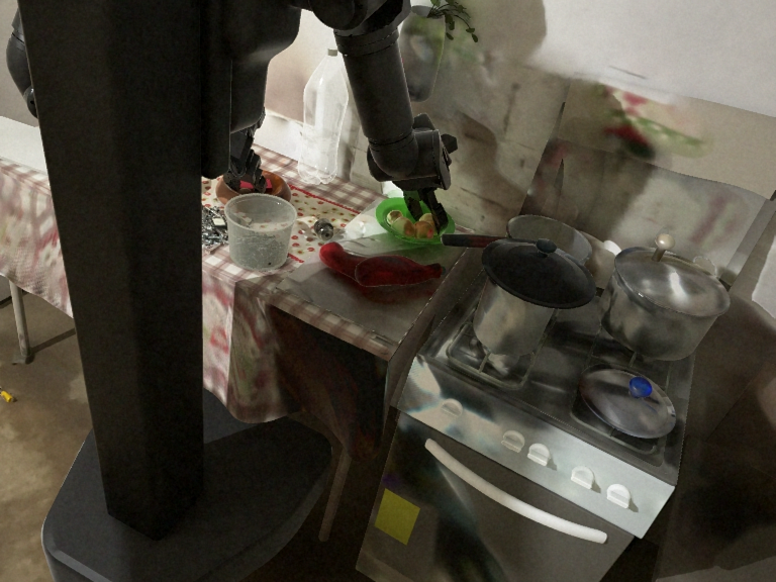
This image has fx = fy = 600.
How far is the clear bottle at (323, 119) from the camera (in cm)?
154.4
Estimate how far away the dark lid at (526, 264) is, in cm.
105.9
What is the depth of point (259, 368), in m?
1.364
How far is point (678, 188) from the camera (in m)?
1.302
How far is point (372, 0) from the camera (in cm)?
80.1
